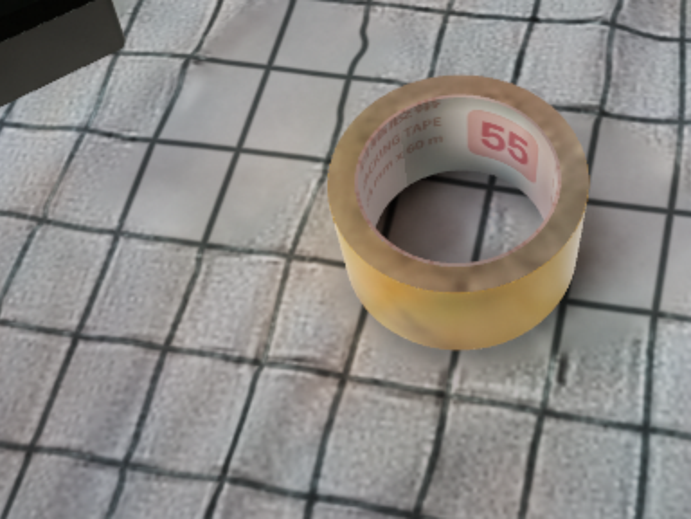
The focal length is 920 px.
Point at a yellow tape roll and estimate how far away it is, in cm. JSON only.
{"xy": [407, 287], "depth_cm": 31.4}
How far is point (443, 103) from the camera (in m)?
0.353
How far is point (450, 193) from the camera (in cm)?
39.0
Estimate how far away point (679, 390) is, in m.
0.343
